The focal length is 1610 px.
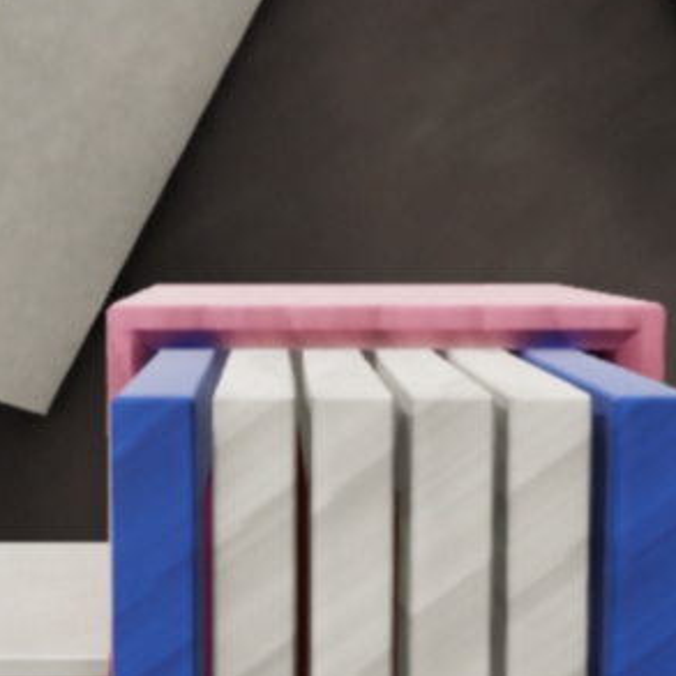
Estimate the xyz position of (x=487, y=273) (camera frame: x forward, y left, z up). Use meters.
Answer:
(0.354, -0.033, 0.014)

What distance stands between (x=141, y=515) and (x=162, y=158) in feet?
1.172

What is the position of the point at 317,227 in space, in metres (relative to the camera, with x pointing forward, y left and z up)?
(0.387, 0.005, 0.026)

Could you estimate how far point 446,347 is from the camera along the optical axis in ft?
0.289

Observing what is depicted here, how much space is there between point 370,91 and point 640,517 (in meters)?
0.332

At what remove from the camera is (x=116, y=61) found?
1.287 ft

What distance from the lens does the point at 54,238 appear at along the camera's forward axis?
401 mm

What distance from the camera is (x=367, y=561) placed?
65 mm

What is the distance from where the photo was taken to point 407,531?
0.066 metres

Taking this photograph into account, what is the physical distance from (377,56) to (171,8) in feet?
0.171

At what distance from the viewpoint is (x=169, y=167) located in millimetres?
417

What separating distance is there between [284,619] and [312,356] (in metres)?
0.022

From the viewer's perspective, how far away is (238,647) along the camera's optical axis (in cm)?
6.5

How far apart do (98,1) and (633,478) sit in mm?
336

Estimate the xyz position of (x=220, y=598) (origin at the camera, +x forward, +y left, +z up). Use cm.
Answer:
(6.5, 0.5, -1.0)

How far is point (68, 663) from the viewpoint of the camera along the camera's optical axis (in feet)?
0.286

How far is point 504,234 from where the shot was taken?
0.355 metres
